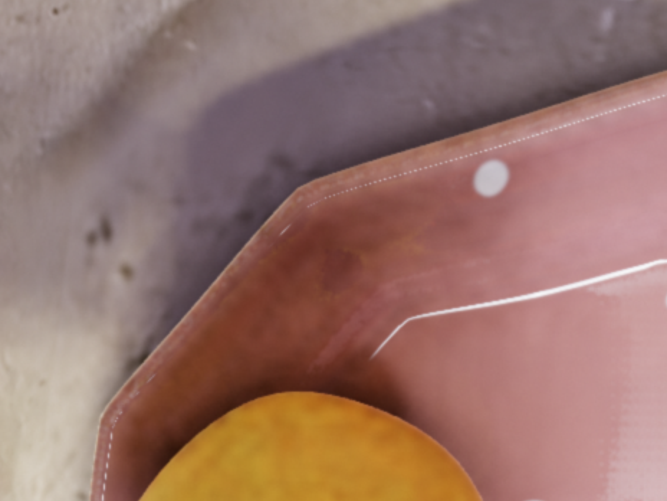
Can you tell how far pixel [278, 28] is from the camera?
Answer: 11.5 cm.
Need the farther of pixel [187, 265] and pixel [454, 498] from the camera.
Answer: Pixel [187, 265].
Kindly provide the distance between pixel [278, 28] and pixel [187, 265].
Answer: 4.5 cm.
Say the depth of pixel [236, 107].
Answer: 11.9 cm.
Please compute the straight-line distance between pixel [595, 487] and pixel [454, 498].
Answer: 3.3 cm.
